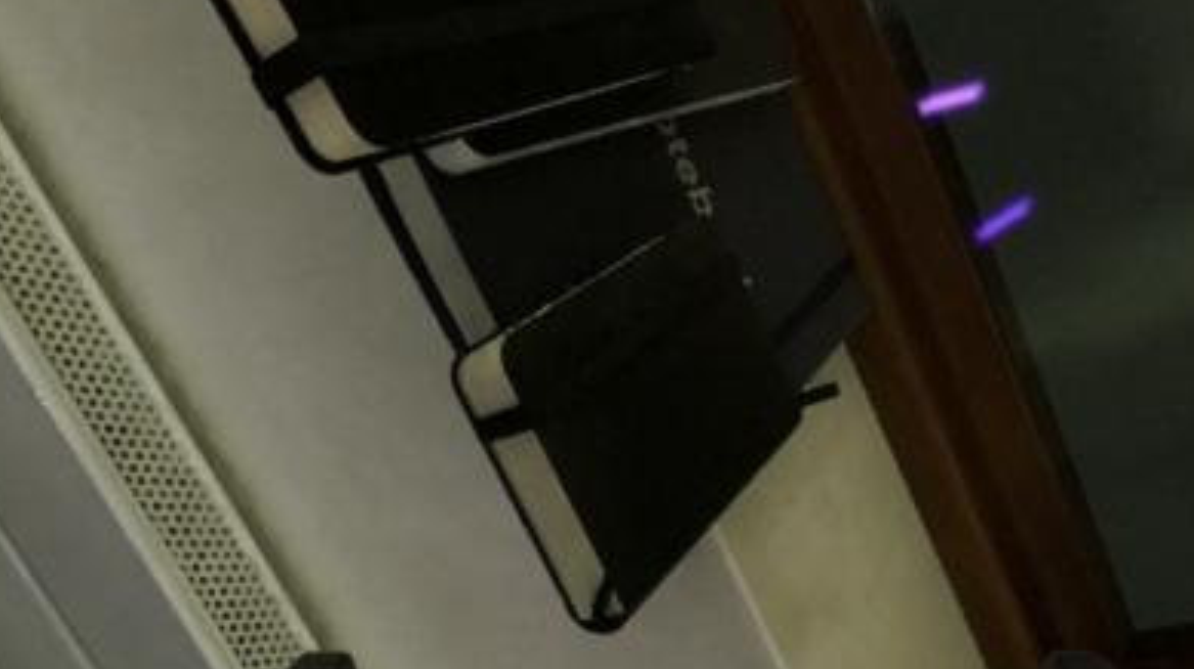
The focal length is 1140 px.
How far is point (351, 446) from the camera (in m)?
0.39
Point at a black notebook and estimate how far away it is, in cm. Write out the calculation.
Position in the image: (682, 425)
Edges: (572, 285), (715, 521)
Size in pixels = √((715 - 572)² + (521 - 285)²) = 276 px
True size ≈ 6.7 cm
Distance from the camera = focal length · true size / size in pixels = 1140 · 6.7 / 276 = 27.7 cm
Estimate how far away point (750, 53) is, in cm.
36.9
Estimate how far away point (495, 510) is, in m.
0.38
